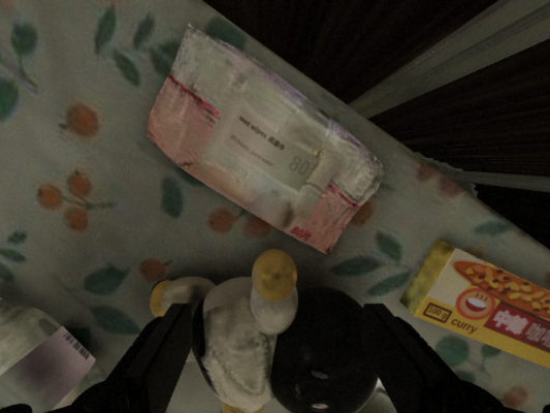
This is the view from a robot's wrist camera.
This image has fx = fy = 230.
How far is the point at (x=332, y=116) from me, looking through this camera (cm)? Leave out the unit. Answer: 18.4
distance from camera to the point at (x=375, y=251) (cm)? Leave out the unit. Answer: 20.7
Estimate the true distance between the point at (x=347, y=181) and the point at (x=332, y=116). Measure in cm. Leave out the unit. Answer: 5.4
